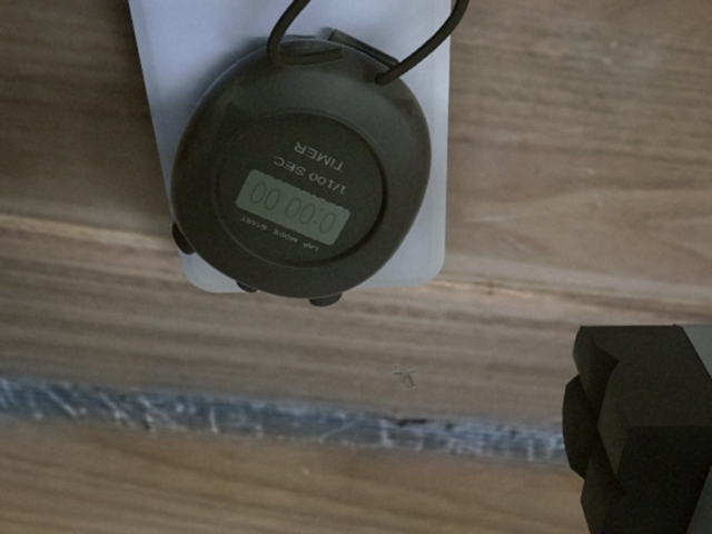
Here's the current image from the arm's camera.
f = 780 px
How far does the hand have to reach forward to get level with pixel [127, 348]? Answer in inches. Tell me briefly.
For the fingertips to be even with pixel [127, 348], the arm must advance 5.9 in.

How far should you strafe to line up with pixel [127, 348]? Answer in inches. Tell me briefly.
Relative to the jaws, the side-to-side position of pixel [127, 348] is 2.6 in to the left.

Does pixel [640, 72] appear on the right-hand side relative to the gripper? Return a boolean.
true

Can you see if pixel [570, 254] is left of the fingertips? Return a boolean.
false

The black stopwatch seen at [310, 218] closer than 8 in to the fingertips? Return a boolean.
true

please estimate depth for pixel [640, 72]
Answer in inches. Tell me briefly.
The z-distance from the camera to pixel [640, 72] is 8.8 in.

